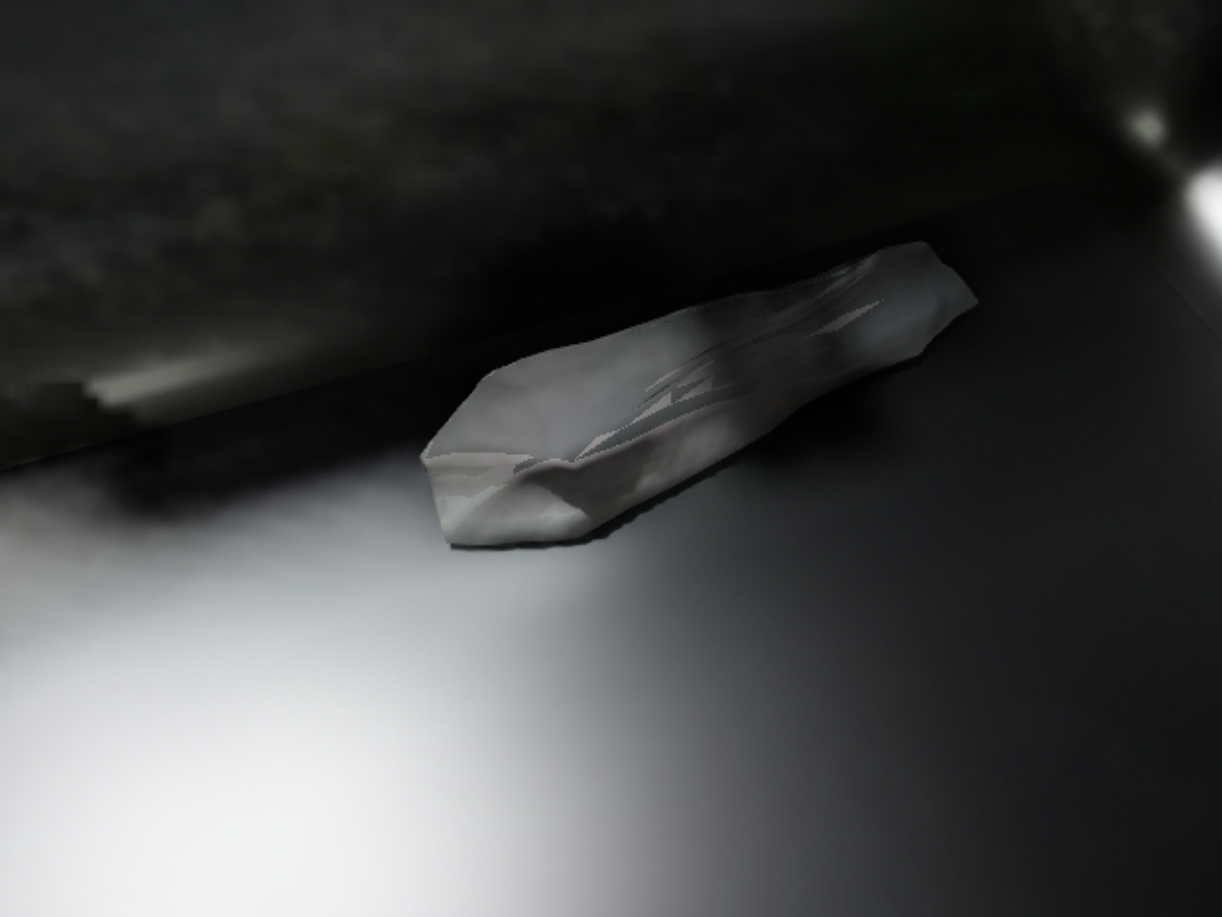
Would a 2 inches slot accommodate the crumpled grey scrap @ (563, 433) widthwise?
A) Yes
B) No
A
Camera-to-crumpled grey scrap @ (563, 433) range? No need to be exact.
5 inches
